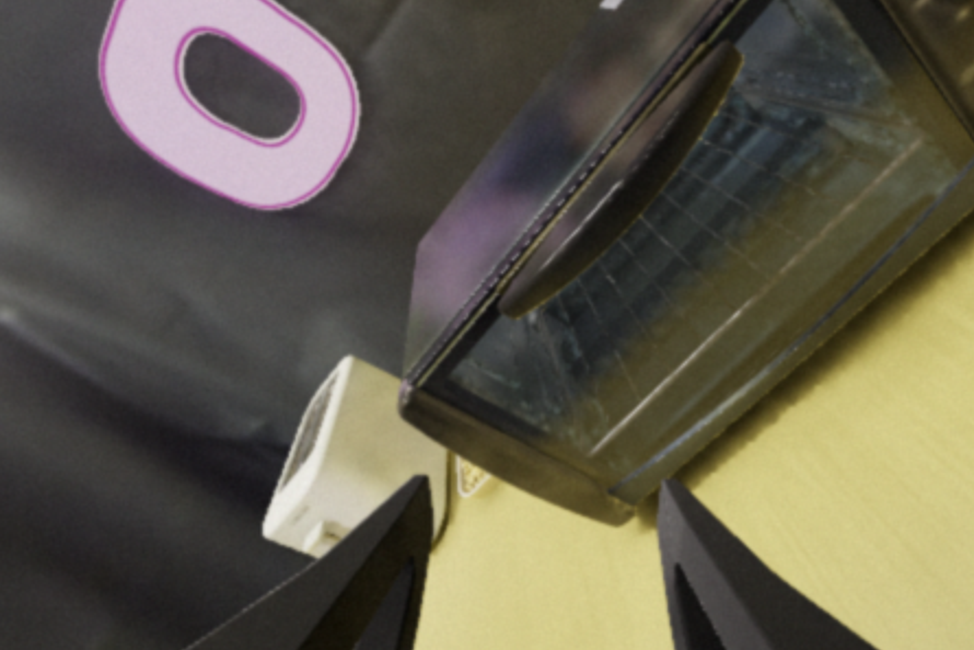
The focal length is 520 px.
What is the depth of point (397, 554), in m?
0.084
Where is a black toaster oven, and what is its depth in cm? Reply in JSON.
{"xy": [734, 248], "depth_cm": 26.8}
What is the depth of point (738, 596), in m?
0.064
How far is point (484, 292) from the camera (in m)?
0.267
